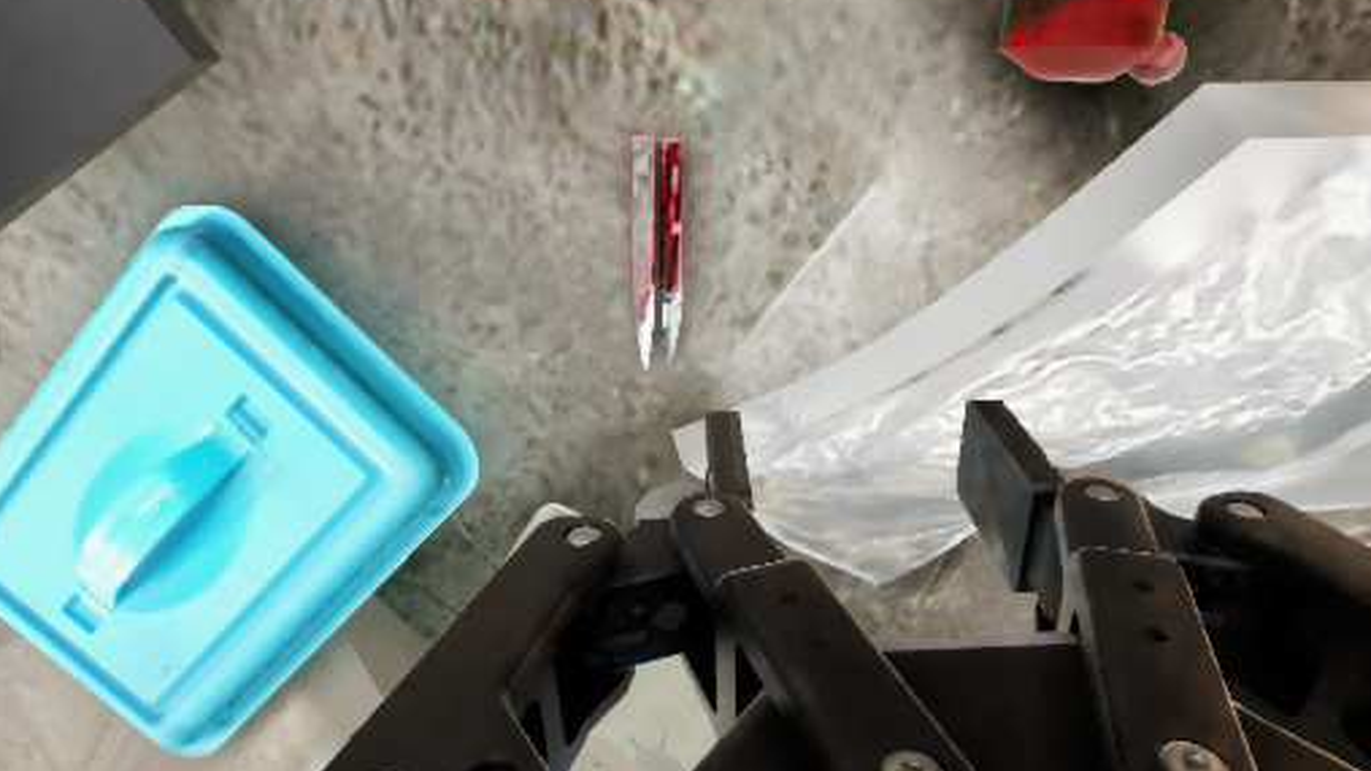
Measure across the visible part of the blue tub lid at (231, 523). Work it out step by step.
True span ≈ 16.9 cm
Endpoints: (59, 359), (337, 625)
Apparent span = √((337 − 59)² + (625 − 359)²) = 385 px
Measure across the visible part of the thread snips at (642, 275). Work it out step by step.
True span ≈ 9.8 cm
Endpoints: (642, 135), (642, 357)
Apparent span = 357 − 135 = 222 px
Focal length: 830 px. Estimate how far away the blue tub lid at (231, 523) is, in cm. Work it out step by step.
Depth = focal length × true span / apparent span = 830 × 16.9 / 385 = 36.4 cm
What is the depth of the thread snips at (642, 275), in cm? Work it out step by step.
Depth = focal length × true span / apparent span = 830 × 9.8 / 222 = 36.6 cm
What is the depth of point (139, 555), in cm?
38.8
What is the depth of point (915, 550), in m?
0.415
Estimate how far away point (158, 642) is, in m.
0.414
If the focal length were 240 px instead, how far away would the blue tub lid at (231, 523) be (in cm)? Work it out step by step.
Depth = focal length × true span / apparent span = 240 × 16.9 / 385 = 10.5 cm
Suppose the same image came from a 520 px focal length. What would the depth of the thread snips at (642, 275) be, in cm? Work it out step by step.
Depth = focal length × true span / apparent span = 520 × 9.8 / 222 = 23.0 cm
